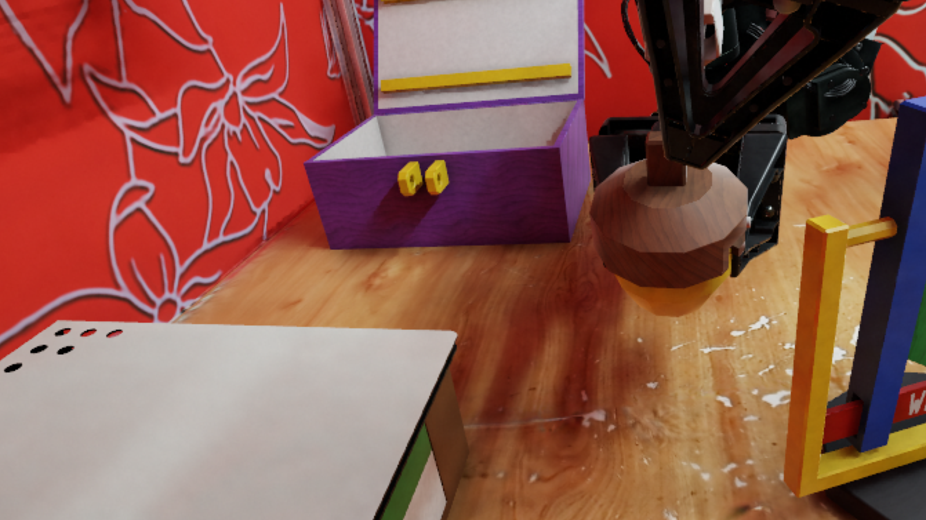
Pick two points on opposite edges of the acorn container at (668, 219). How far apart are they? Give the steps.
Physical size ≈ 6.6 cm
Edges: (601, 183), (731, 253)
Size in the image = sqrt((731 - 601)^2 + (253 - 183)^2) = 148 px
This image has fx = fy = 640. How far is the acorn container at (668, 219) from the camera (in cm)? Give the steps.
Distance from the camera = focal length * physical size / size in the image = 640 * 6.6 / 148 = 28.5 cm
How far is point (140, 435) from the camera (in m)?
0.273
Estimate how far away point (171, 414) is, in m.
0.283
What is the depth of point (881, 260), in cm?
24.2
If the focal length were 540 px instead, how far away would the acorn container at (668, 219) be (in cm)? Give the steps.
Distance from the camera = focal length * physical size / size in the image = 540 * 6.6 / 148 = 24.1 cm
